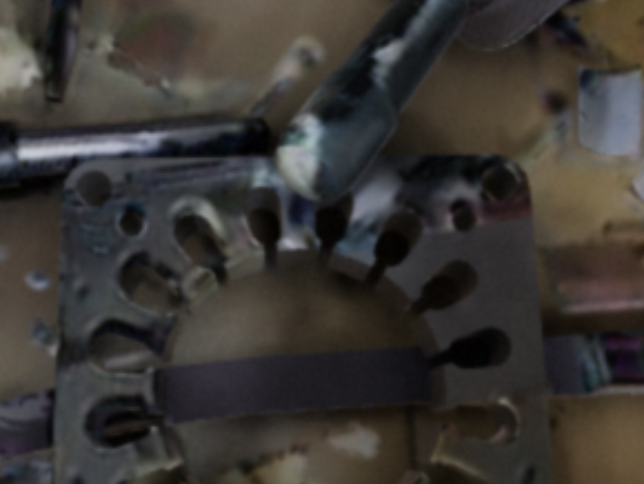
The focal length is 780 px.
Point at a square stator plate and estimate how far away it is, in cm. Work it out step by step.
Pixel: (436, 214)
Edge pixels: (56, 384), (545, 384)
Span in pixels = 545 - 56 = 489 px
Actual span ~ 7.5 cm
Distance = focal length * actual span / span in pixels = 780 * 7.5 / 489 = 12.0 cm
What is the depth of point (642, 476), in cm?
13.7
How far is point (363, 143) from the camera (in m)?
0.11
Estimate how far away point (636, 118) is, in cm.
14.6
